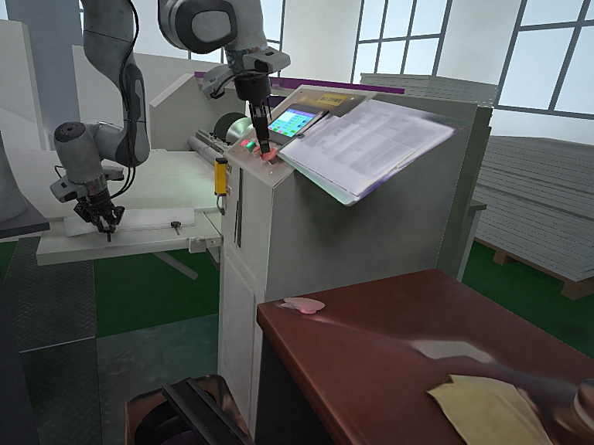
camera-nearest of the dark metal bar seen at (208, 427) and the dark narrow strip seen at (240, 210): dark metal bar
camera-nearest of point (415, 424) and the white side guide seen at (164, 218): point (415, 424)
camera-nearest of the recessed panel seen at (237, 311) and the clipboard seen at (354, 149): clipboard
